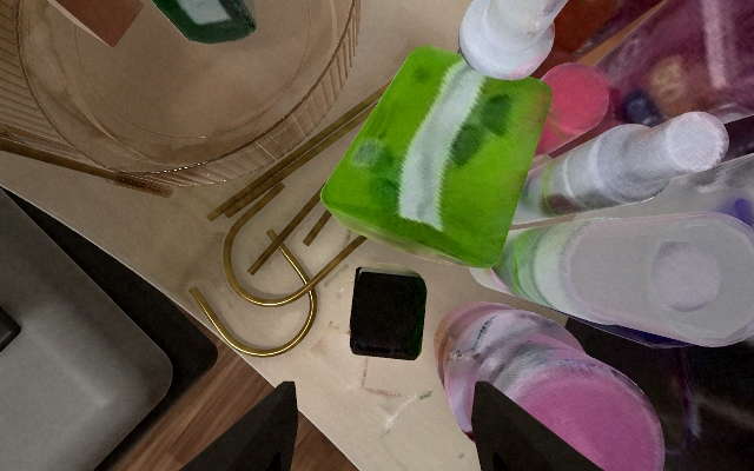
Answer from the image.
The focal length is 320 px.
Input: Can you see if point (467, 342) is left of the fingertips?
Output: No.
Input: To get my fingers lined up with the green pack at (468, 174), which way and how far do I move sideways?
Output: Right 4 cm.
Input: In 3D, how far are the fingertips from the loose gold rod at (305, 209)?
Output: ~16 cm.
Input: Which direction and how far sideways to align the fingertips with point (54, 264)?
Output: Left 36 cm.
